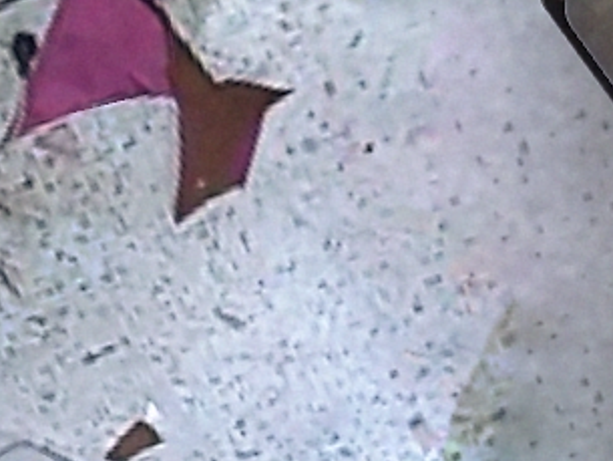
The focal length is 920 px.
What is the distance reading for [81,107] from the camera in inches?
50.49

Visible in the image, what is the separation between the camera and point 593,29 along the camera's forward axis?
1.014 m

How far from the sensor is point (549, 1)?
109.1 centimetres

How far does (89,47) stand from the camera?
1253 mm

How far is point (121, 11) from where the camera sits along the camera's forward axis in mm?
1232

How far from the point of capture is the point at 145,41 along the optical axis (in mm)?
1243

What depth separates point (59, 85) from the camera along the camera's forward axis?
4.181ft

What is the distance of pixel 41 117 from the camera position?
4.239ft
